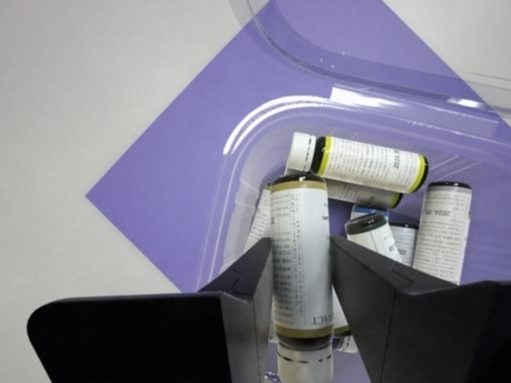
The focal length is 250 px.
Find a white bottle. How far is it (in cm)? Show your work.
Location: (301, 291)
Endpoints: (298, 174), (304, 349)
Size in pixels = √((304 − 298)² + (349 − 174)²) = 175 px
Real size ≈ 6.3 cm
Distance = focal length × real size / size in pixels = 250 × 6.3 / 175 = 9.0 cm
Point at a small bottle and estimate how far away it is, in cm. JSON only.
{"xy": [438, 247], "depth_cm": 14.7}
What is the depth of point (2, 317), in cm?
19.4
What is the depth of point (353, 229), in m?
0.145
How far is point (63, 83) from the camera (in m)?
0.192
